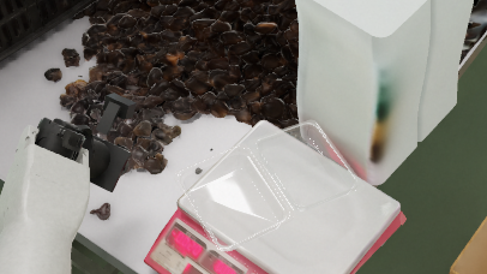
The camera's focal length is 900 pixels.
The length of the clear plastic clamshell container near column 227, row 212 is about 0.27m.
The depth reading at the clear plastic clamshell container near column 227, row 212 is 1.45m.
